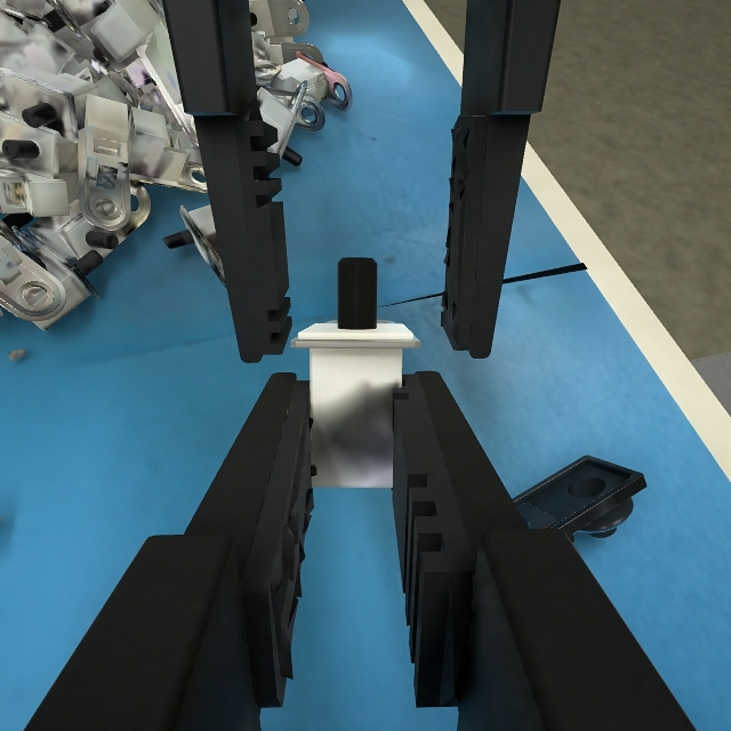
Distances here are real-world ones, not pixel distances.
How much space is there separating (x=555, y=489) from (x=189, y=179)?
0.18m

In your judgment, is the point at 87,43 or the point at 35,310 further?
the point at 87,43

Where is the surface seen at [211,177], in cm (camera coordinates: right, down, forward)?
(-2.3, -2.8, 7.0)

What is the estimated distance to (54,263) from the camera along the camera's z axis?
16.2 centimetres

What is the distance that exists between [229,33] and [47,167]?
0.447 ft

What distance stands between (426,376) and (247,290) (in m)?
0.03

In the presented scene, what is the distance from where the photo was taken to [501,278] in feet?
0.26

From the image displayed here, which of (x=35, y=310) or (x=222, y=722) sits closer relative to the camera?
(x=222, y=722)

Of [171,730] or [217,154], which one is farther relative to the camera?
[217,154]

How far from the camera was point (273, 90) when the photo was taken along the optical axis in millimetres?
218

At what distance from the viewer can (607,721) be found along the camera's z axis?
21 millimetres

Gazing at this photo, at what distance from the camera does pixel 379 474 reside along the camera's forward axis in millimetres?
66

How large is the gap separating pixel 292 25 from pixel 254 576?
0.905 ft

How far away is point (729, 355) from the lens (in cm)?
72.5

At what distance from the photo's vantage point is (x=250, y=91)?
77 mm

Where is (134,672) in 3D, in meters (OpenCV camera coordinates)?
(-0.012, 0.015, 0.024)

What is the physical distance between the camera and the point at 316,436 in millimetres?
65
